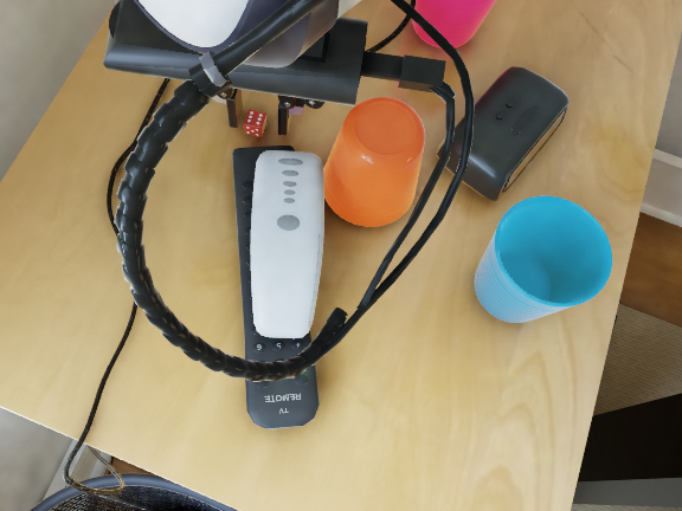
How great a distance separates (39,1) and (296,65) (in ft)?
1.05

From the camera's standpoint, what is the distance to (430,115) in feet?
1.82

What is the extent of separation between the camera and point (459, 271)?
50.6cm

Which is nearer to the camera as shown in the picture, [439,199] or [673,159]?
[439,199]

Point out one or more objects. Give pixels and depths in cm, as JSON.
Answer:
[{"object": "black rounded case", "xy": [515, 134], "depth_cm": 50.3}, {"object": "white remote control", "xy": [275, 222], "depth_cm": 44.0}, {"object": "black cable", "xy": [83, 435], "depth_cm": 43.0}, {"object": "orange cup", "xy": [390, 131], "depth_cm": 44.5}, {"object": "blue cup", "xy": [518, 269], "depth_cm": 50.7}]

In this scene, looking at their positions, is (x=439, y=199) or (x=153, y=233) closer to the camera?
(x=153, y=233)

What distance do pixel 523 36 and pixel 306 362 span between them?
1.358ft

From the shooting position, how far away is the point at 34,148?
507 millimetres

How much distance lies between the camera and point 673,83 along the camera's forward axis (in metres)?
1.12

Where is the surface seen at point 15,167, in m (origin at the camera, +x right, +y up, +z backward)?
(-0.258, 0.070, -0.500)

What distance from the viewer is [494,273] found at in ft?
1.42

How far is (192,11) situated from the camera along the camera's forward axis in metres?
0.20

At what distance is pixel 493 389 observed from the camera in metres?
0.48

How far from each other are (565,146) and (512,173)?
0.278 feet

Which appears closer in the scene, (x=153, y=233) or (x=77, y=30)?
(x=153, y=233)

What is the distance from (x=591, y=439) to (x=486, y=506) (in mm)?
539

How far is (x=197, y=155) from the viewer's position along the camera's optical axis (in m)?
0.52

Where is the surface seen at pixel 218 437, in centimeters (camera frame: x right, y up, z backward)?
(-8.5, -12.6, -44.5)
